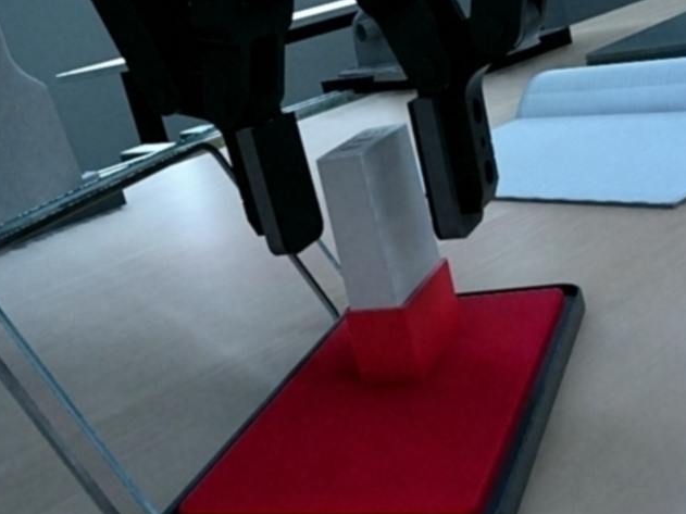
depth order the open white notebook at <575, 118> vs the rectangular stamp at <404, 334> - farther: the open white notebook
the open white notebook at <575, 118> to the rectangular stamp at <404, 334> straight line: 0.350m
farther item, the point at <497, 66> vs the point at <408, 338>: the point at <497, 66>
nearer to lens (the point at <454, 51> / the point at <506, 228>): the point at <454, 51>
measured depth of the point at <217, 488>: 0.222m
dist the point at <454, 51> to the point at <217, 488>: 0.118m
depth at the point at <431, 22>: 0.216m
